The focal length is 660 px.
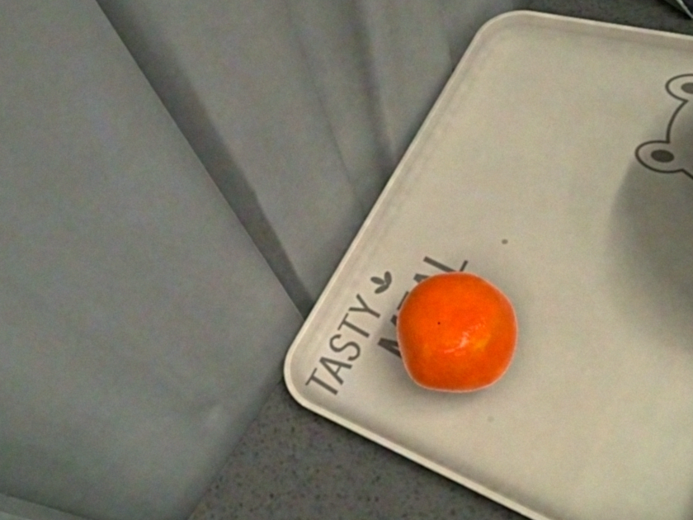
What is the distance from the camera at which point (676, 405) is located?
39.6cm

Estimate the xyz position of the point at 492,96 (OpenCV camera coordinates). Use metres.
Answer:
(0.119, -0.133, 0.552)

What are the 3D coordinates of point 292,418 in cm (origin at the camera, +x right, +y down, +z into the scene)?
(-3.7, 11.0, 44.9)

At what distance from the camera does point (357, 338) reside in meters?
0.466

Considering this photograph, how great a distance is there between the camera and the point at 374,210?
0.504 m

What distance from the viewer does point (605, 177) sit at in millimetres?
489

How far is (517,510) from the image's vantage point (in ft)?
1.221

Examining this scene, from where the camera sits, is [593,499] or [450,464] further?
[450,464]

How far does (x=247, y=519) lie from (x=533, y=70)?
1.357 feet

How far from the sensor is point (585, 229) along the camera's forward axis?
0.471 meters

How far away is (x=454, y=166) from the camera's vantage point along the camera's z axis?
0.525 metres

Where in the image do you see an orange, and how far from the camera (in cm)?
(449,329), 37.8 cm

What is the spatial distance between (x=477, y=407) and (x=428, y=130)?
9.06 inches

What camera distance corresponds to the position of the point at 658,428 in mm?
391

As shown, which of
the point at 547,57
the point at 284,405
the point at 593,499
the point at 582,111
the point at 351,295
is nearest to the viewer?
the point at 593,499

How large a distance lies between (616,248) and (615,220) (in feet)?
0.073

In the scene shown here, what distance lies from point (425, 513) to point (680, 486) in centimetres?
14.6

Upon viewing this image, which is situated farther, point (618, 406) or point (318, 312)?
point (318, 312)
